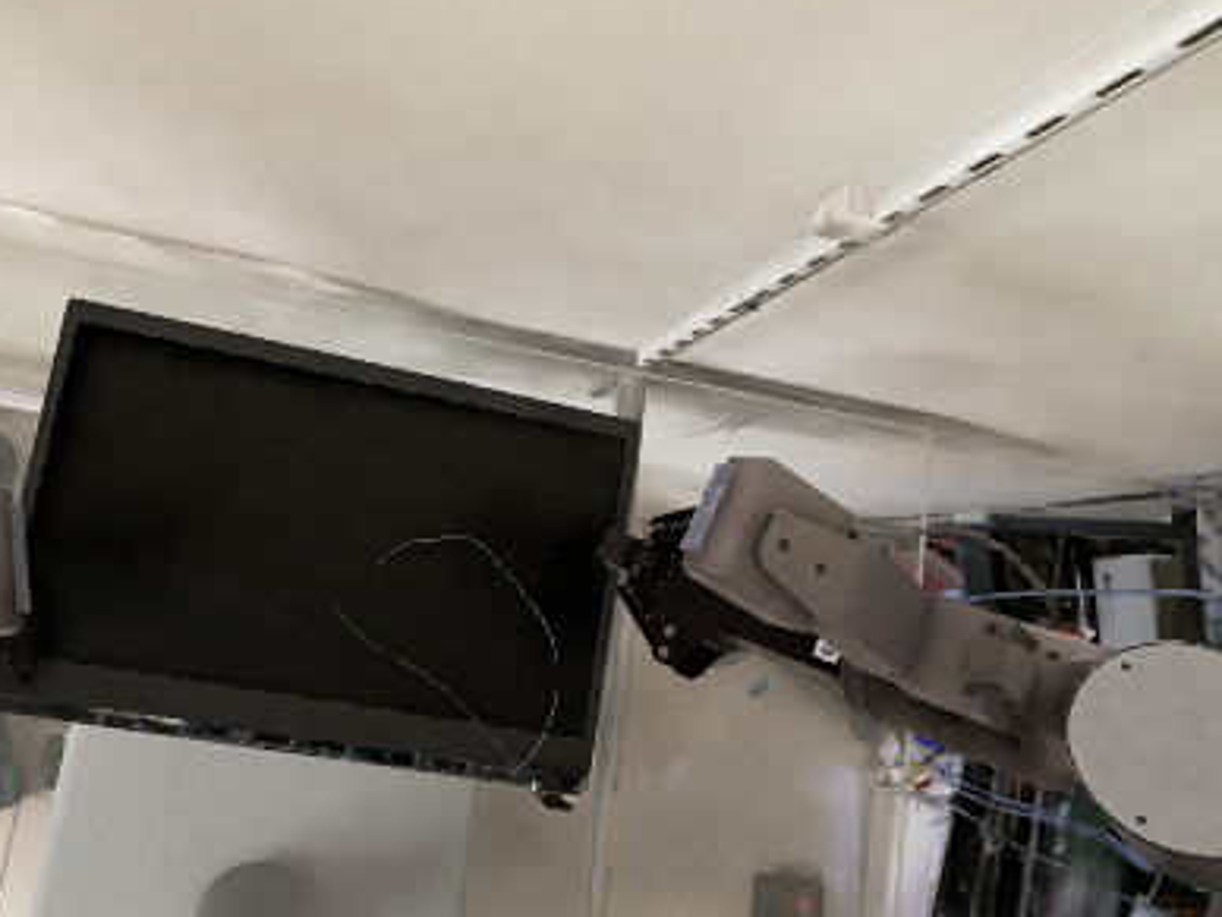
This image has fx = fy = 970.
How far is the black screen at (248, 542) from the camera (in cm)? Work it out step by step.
Actual size: about 32.0 cm
Opposite edges: (35, 500), (601, 613)
Size in the image = sqrt((601 - 35)^2 + (613 - 500)^2) = 577 px
Depth = focal length * actual size / size in the image = 970 * 32.0 / 577 = 53.8 cm
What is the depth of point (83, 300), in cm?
52.0
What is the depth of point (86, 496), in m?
0.524
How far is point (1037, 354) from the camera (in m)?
0.504
